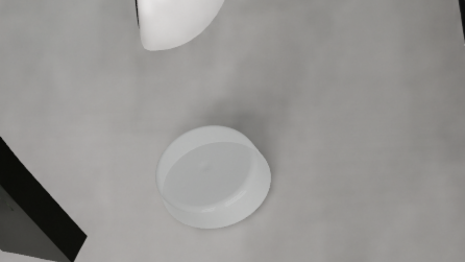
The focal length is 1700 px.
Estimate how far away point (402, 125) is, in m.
0.421
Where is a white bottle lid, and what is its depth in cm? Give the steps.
Position in the image: (238, 182)
Opposite edges: (166, 207), (256, 147)
Size in pixels = sqrt((256 - 166)**2 + (207 - 147)**2) = 108 px
Actual size ~ 2.7 cm
Distance = focal length * actual size / size in pixels = 1700 * 2.7 / 108 = 42.5 cm
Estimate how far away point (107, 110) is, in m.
0.456
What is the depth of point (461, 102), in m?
0.419
